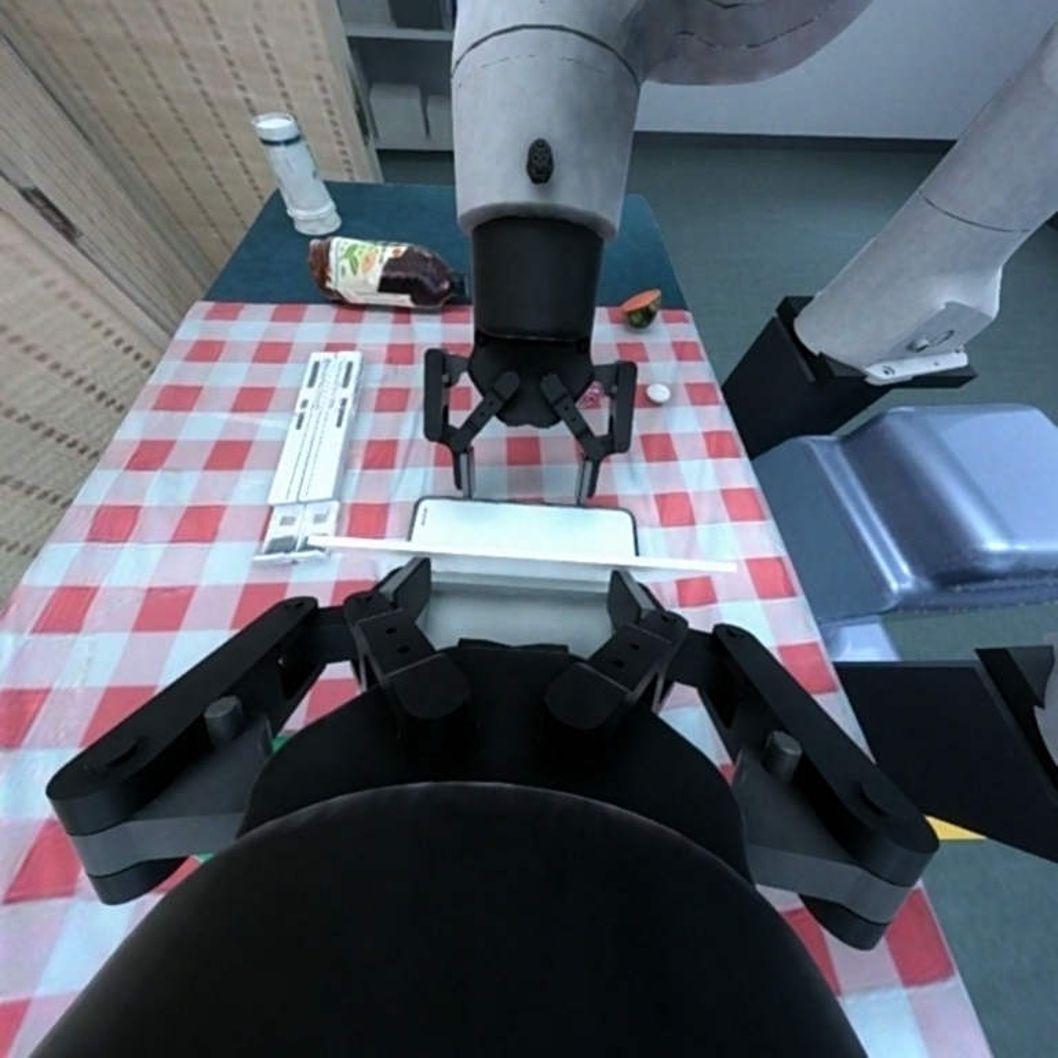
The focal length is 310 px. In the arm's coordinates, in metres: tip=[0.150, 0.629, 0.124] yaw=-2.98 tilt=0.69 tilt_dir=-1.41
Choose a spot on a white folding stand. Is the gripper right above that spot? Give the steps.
White folding stand: at (307, 500)
Where the gripper would land: (518, 614)
Offset right in the picture ≈ -0.218 m
Offset up in the picture ≈ 0.095 m
Picture right, in the arm's axes = (cos(yaw), sin(yaw)) = (cos(-2.98), sin(-2.98)) = (-0.987, -0.161)
Picture up, in the arm's axes = (-sin(yaw), cos(yaw)) = (0.161, -0.987)
Move = offset right × picture right + offset up × picture up = -0.218 × (-0.987, -0.161) + 0.095 × (0.161, -0.987) = (0.230, -0.059) m
Goal = tip + move = (0.150, 0.629) + (0.230, -0.059) = (0.380, 0.570) m
Distance to move = √(0.230² + (-0.059)²) = 0.237 m
Lined up (within 0.02 m)? 0.237 ≥ 0.02, so no
